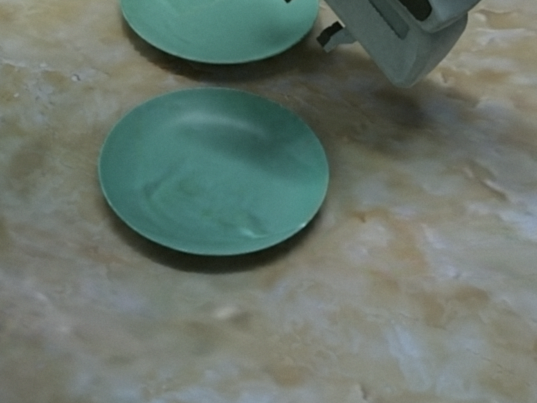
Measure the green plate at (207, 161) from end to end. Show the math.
True size ≈ 17.7 cm
Edges: (98, 171), (328, 171)
Apparent size = 328 - 98 = 230 px
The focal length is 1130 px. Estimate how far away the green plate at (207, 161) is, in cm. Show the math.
Distance = focal length × true size / apparent size = 1130 × 17.7 / 230 = 87.0 cm
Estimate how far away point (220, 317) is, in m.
0.798
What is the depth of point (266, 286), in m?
0.818
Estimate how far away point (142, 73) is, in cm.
95.7
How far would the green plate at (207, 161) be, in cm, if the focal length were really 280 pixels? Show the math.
Distance = focal length × true size / apparent size = 280 × 17.7 / 230 = 21.5 cm
